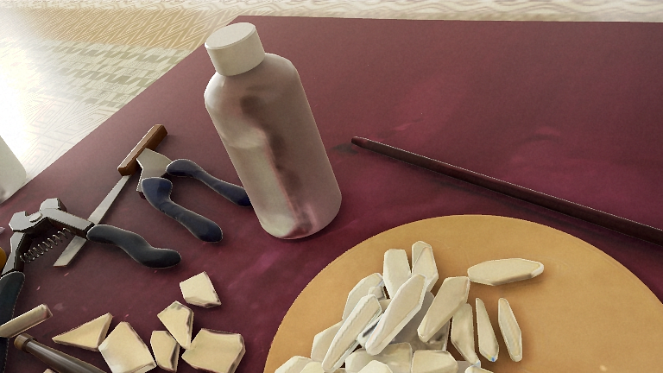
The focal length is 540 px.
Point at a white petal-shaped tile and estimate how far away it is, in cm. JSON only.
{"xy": [409, 304], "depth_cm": 27.8}
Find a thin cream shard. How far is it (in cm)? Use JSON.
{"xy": [15, 328], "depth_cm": 35.7}
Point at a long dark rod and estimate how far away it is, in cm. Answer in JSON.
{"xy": [496, 186], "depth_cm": 34.8}
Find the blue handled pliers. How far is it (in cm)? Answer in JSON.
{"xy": [161, 190], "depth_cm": 43.9}
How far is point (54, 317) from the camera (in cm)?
37.7
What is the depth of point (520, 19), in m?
0.54
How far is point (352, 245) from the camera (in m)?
0.35
